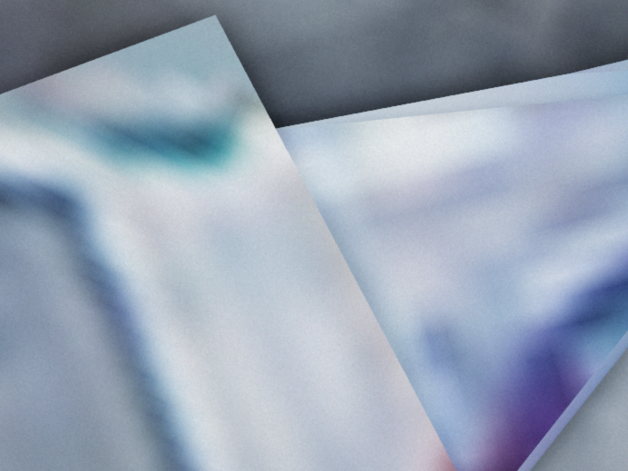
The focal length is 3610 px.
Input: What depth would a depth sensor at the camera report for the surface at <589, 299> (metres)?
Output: 0.594 meters
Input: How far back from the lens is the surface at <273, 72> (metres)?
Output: 0.622 meters
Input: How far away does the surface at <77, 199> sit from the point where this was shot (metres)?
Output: 0.587 meters
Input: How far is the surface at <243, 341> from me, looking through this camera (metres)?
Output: 0.582 meters
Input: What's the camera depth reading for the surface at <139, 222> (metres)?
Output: 0.587 meters
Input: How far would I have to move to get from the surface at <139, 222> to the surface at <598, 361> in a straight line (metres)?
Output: 0.078 meters
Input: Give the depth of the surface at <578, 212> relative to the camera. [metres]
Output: 0.597 meters
